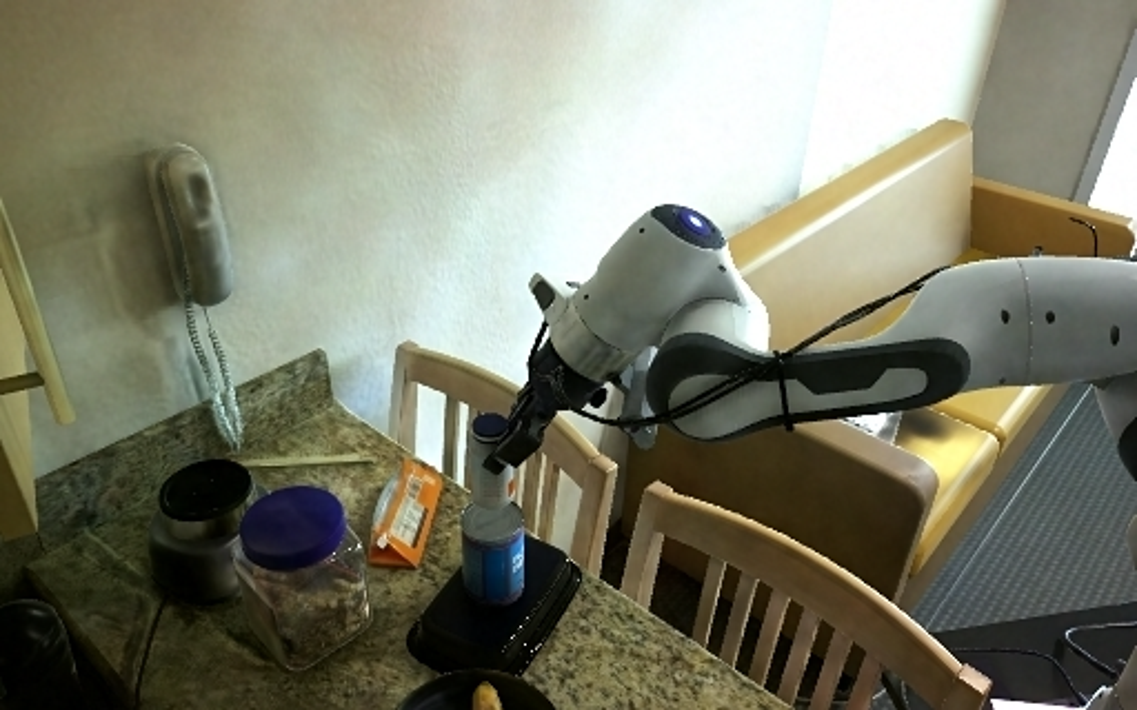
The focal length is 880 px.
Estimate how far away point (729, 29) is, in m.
1.968
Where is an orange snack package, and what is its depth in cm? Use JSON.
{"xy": [416, 511], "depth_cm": 121.8}
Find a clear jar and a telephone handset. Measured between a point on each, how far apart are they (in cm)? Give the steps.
Clear jar: at (325, 602), depth ~ 99.1 cm
Telephone handset: at (198, 236), depth ~ 110.4 cm
Difference in the image plane ~ 46.8 cm
Depth difference = 110.4 - 99.1 = 11.3 cm
Distance = sqrt(difference in the image plane**2 + depth difference**2) = sqrt(46.8**2 + 11.3**2) = 48.1 cm
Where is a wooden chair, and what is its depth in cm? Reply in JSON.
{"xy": [880, 626], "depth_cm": 102.9}
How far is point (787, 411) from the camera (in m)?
0.728
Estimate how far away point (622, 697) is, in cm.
100.3
